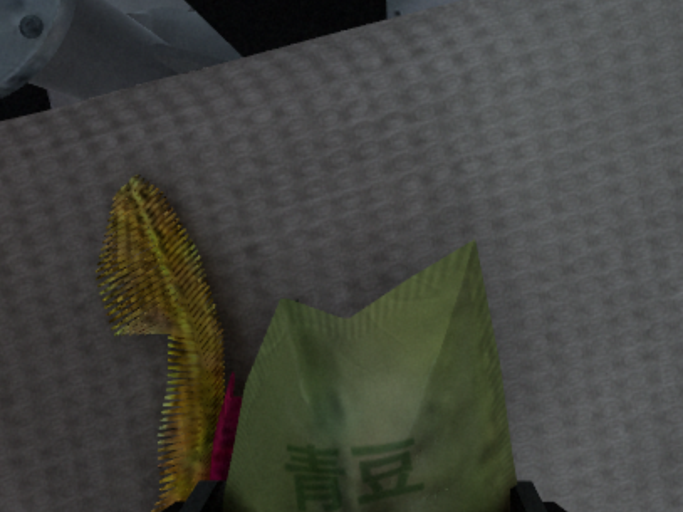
Along the viewing direction, how far away is the yellow green packet located at (356,435)? (in inches)
=> 5.2
Tell me how far into the scene the surface at (208,378) sits, measured from the camera. (in inches)
=> 8.9
distance camera the surface at (220,506)
(in inches)
=> 6.3
i need the depth for the surface at (331,487)
(in inches)
=> 5.3
What's the straight distance from the yellow green packet located at (356,435) over to the surface at (212,408)? (in inches)
=> 4.2
Is the surface at (212,408) in excess of 5 inches from the lens? Reply YES or NO.
=> YES
Tell me the distance between the camera and the surface at (361,341). (in inches)
=> 5.6
Based on this photo, what's the distance between the surface at (323,457) and the surface at (208,378)? (in inches)
=> 4.0
